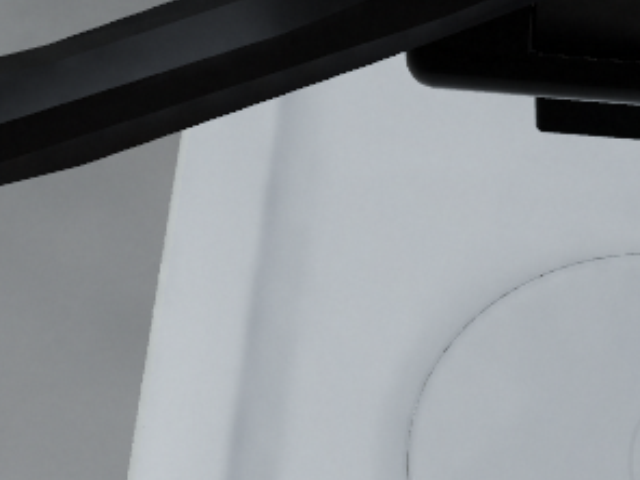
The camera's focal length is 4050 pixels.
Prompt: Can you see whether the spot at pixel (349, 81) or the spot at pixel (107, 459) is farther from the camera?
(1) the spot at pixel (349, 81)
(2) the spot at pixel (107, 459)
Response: 2

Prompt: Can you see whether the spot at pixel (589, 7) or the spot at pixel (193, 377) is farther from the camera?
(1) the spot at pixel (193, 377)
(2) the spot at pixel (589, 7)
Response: 1

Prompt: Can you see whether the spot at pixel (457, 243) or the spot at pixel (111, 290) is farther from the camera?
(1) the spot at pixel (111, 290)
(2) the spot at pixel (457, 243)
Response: 1

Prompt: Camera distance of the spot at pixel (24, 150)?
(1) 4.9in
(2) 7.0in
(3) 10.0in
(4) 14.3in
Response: 2

